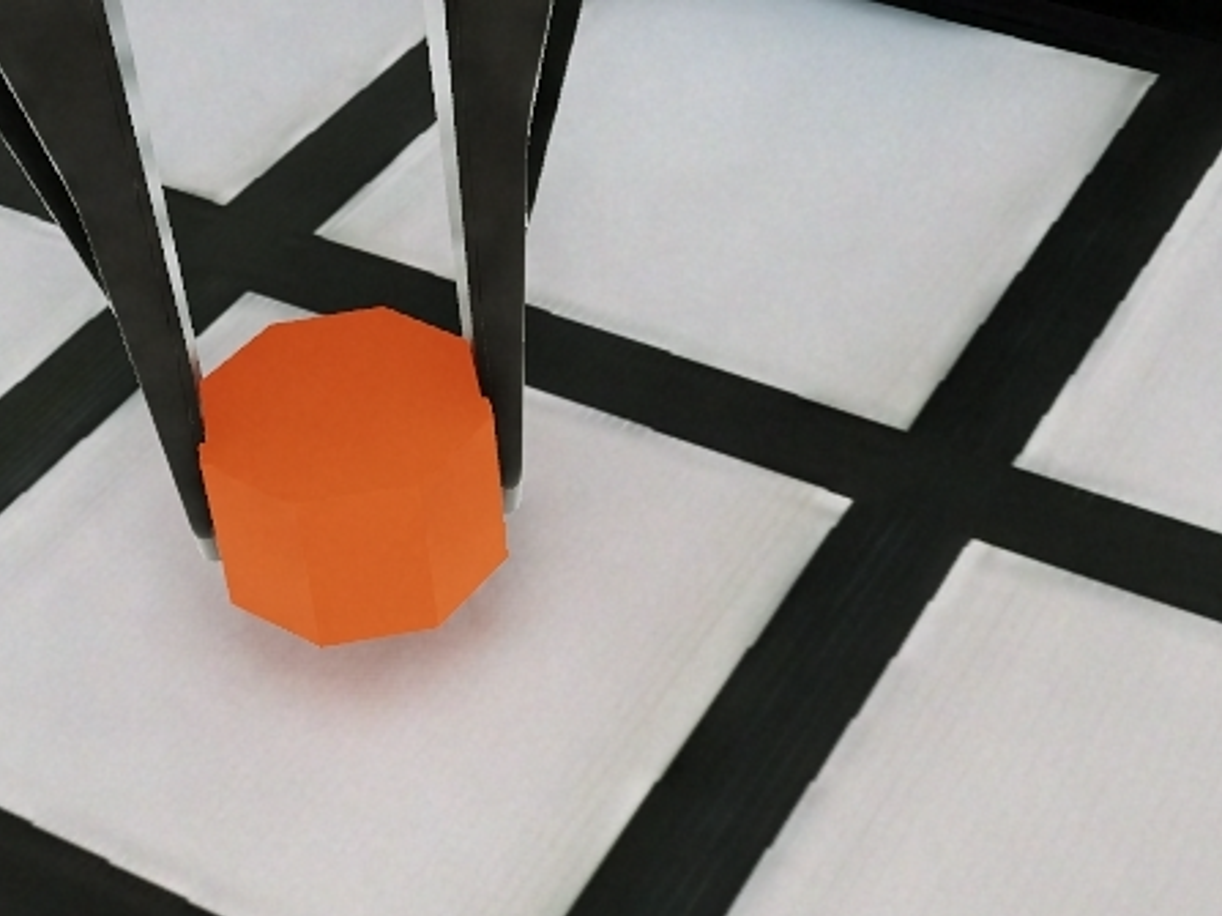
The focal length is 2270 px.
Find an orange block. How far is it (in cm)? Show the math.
Pixel: (304, 466)
Edges: (325, 315), (379, 636)
Apparent size = sqrt((379 - 325)^2 + (636 - 315)^2) = 326 px
Physical size: about 3.5 cm
Distance = focal length * physical size / apparent size = 2270 * 3.5 / 326 = 24.4 cm
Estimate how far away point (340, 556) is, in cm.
22.4
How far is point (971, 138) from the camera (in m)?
0.320
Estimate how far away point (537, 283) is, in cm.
29.6
